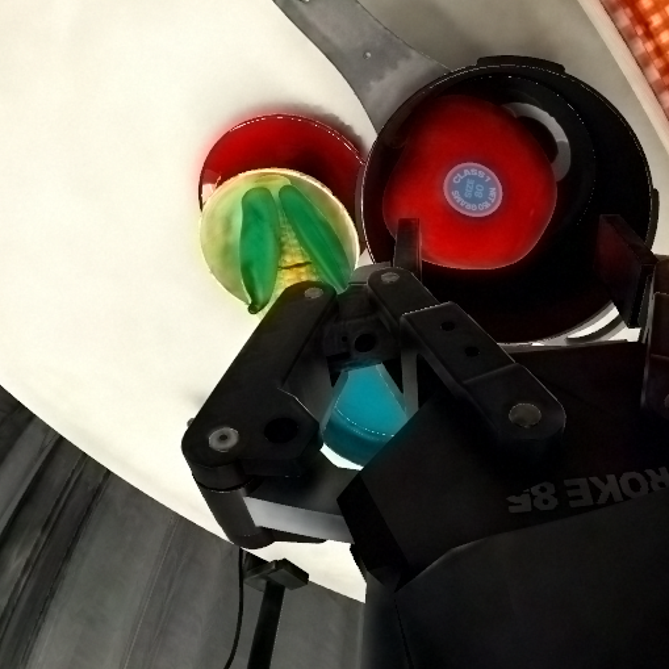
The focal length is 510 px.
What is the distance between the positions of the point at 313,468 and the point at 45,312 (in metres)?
0.349

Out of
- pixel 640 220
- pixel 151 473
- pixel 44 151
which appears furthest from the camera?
pixel 151 473

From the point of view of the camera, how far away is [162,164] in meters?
0.272

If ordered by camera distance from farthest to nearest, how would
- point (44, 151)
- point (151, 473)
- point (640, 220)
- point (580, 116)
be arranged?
point (151, 473), point (44, 151), point (580, 116), point (640, 220)

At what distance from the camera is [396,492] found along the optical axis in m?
0.073

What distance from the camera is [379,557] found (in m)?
0.067

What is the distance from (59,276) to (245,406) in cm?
30.8

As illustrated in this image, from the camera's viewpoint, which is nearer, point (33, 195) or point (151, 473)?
point (33, 195)

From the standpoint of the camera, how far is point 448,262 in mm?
202

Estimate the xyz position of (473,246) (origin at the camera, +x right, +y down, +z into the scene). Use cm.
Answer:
(5.4, -3.4, 19.1)

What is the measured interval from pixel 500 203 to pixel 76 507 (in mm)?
831

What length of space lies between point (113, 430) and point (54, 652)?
0.435 m

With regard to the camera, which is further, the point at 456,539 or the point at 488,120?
the point at 488,120

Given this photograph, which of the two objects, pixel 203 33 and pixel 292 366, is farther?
pixel 203 33

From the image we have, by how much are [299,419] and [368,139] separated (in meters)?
0.199

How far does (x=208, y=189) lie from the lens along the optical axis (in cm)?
26.3

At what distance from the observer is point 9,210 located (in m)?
0.308

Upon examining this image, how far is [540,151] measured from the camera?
19.5 centimetres

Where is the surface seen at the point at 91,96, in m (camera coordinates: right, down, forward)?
(-0.148, -0.129, 0.253)

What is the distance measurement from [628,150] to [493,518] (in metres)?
0.163

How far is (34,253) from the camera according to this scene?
1.066 ft

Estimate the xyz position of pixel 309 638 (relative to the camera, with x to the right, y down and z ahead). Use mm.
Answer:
(-72, 603, 897)

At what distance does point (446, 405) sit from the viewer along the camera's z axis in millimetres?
88
